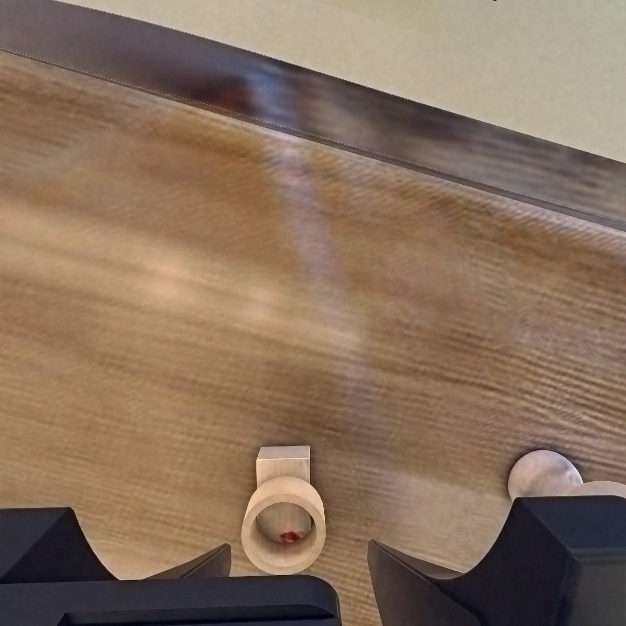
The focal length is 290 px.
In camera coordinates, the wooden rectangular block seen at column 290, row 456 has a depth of 16 cm.
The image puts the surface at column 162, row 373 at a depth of 17 cm.
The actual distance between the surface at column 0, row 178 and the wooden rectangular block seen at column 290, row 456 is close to 23 cm.
